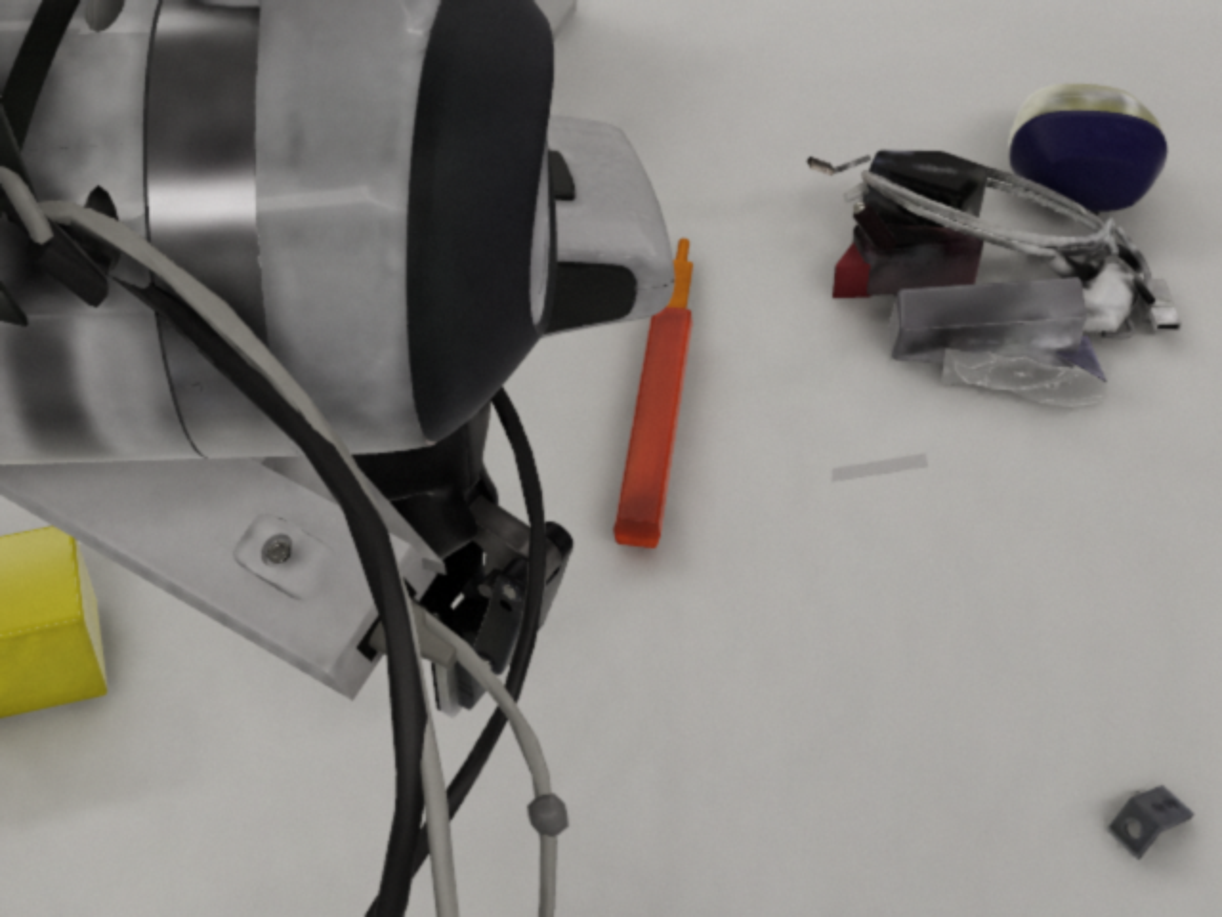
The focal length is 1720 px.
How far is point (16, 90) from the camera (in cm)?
29.5
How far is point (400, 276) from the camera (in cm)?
30.5
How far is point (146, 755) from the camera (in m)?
0.649
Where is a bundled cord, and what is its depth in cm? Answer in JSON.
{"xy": [888, 180], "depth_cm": 81.3}
